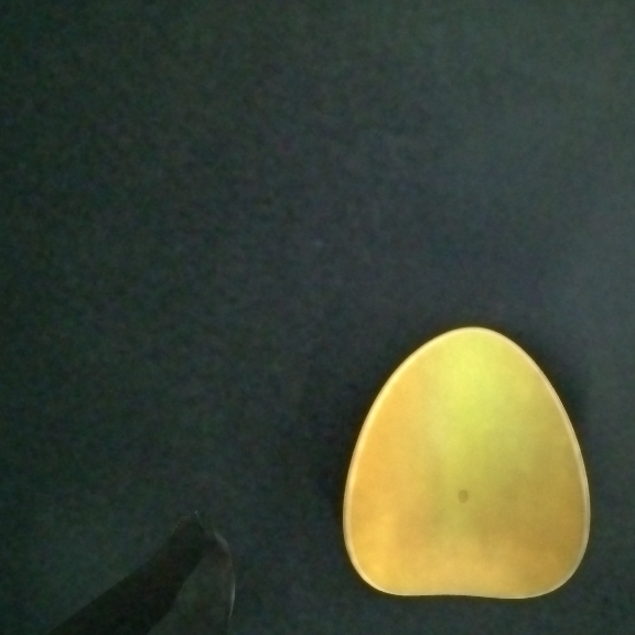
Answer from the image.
(1) Is the width of the chip seen at (466, 442) above 6 cm?
1: No
2: Yes
Solution: 1
(2) Let me know the depth of the chip seen at (466, 442).
1: 9.4 cm
2: 41.5 cm
3: 4.5 cm
4: 19.8 cm
Solution: 1
